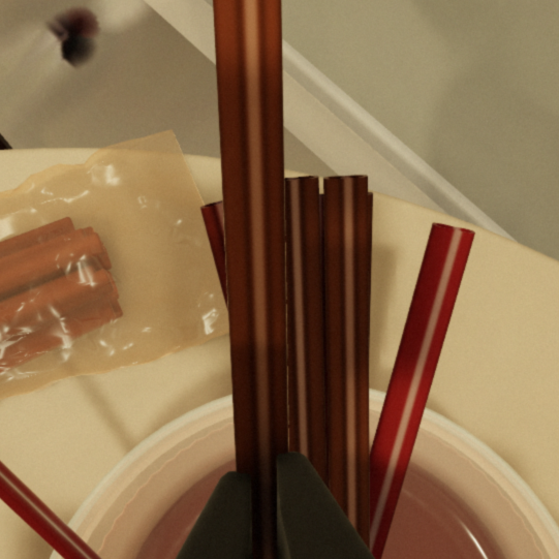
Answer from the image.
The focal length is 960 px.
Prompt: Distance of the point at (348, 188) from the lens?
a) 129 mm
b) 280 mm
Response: a

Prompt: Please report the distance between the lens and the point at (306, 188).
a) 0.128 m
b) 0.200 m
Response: a

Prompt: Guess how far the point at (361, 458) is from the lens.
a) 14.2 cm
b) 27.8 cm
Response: a

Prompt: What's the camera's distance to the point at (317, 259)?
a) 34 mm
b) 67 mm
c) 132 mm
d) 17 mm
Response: c

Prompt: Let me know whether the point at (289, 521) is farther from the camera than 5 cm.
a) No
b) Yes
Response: b

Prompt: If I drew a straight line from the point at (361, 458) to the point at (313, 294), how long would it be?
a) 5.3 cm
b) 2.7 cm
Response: b

